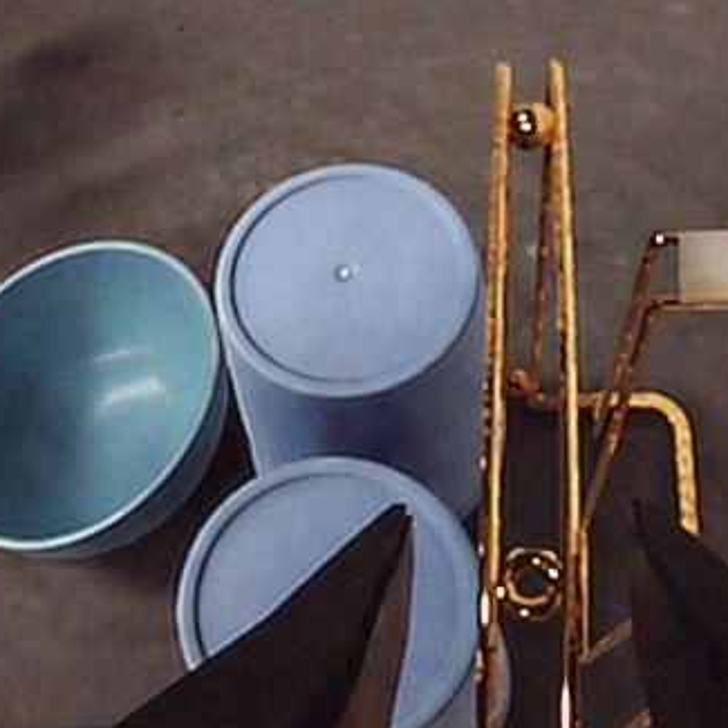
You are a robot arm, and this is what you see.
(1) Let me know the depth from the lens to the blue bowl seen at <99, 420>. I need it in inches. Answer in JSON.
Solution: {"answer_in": 13.9}
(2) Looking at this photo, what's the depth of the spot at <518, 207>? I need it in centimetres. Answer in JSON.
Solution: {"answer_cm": 37.4}
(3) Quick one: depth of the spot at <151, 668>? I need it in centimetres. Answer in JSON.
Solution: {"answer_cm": 30.2}
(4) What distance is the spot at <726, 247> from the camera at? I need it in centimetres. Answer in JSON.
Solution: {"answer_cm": 18.0}
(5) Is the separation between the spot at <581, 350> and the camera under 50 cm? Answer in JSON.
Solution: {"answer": true}
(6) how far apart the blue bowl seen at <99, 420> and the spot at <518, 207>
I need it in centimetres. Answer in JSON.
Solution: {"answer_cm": 19.7}
